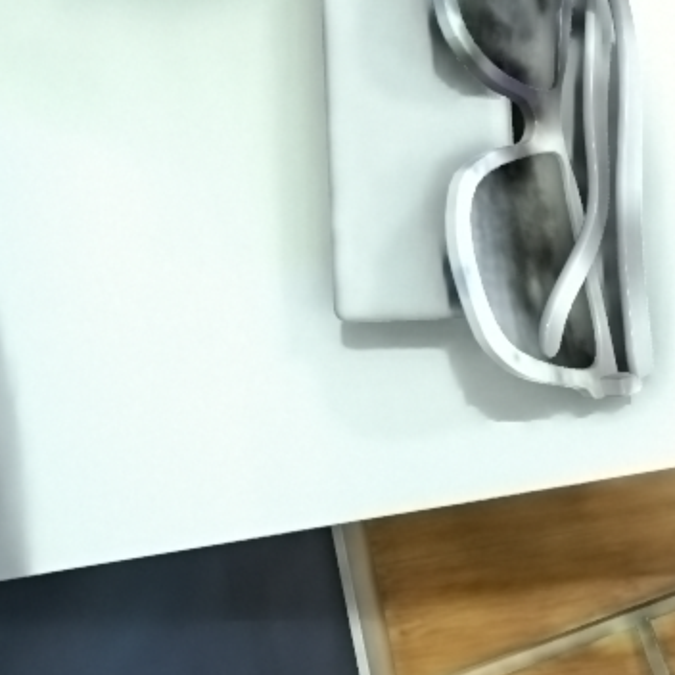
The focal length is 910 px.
depth of the point at (633,622)
Report lengths in m. Round it.
=> roughly 0.97 meters
Less than 0.2 meters between the lens and the point at (0,256)?
=> no
Give me the depth of the point at (417,622). Report lengths in m. Round it.
=> roughly 1.05 meters
Identify the one closer to the camera: the point at (171,595) or the point at (583,658).
=> the point at (171,595)
Quick one: depth of the point at (378,125)? Report lengths in m. Round it.
=> roughly 0.24 meters
